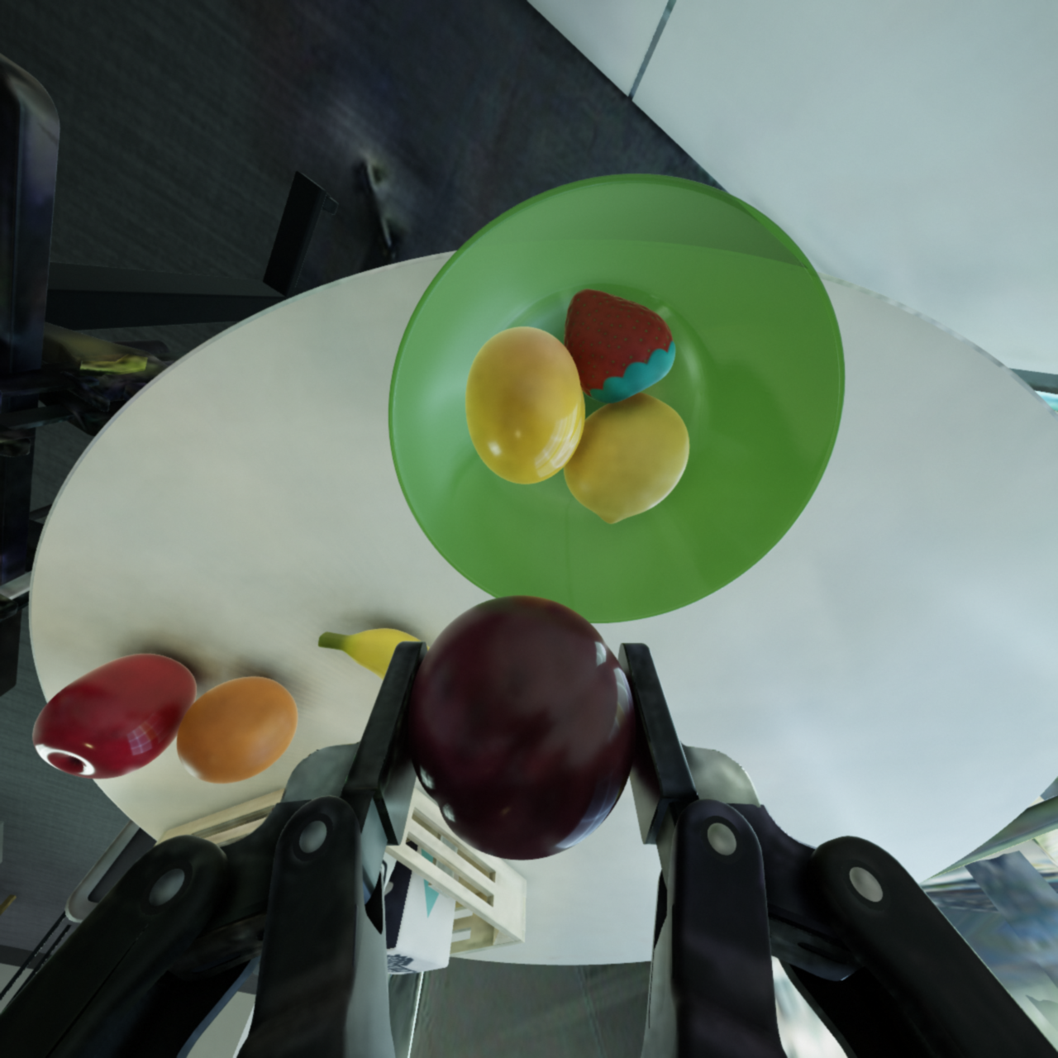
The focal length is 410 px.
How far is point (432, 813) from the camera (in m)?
0.401
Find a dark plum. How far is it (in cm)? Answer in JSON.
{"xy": [501, 741], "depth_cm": 7.3}
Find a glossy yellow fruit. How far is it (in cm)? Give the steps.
Pixel: (541, 415)
Endpoints: (506, 329), (542, 480)
Size in pixels = √((542 - 506)² + (480 - 329)²) = 155 px
Real size ≈ 6.1 cm
Depth = focal length · real size / size in pixels = 410 · 6.1 / 155 = 16.1 cm
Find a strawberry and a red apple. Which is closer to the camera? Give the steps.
Strawberry: at (623, 350), depth ≈ 16.1 cm
Red apple: at (135, 700), depth ≈ 27.2 cm
Depths: 16.1 < 27.2
Closer to the camera: strawberry
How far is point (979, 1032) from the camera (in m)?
0.047
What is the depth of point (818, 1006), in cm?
6.4
